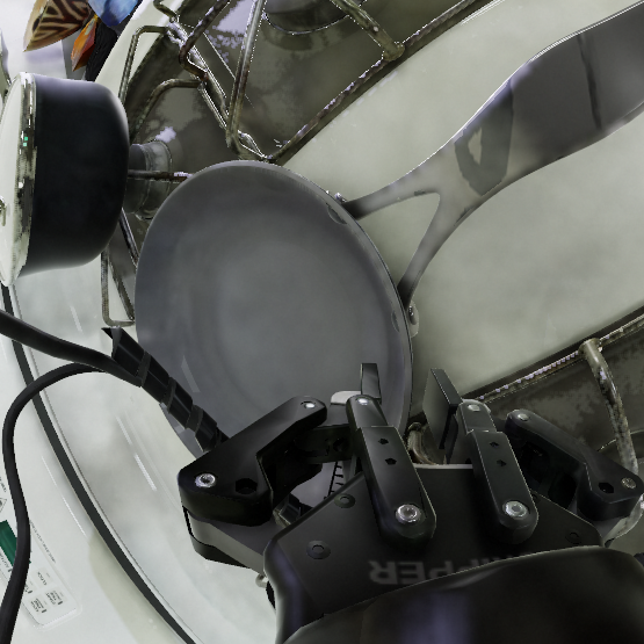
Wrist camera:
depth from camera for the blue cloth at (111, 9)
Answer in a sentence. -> Looking through the camera, the blue cloth at (111, 9) is about 19 in away.
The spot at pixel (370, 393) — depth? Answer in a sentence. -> From where the picture was taken, the spot at pixel (370, 393) is about 5 in away.
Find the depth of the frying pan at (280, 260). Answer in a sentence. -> Seen from the camera, the frying pan at (280, 260) lies at a depth of 8 in.
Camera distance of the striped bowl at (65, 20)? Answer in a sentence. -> In this image, the depth of the striped bowl at (65, 20) is roughly 21 in.
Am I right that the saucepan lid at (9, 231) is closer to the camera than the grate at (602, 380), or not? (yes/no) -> No
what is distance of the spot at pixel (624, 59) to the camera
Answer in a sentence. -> Judging by eye, the spot at pixel (624, 59) is 2 in from the camera.
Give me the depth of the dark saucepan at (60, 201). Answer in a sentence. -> The dark saucepan at (60, 201) is at a depth of 7 in.
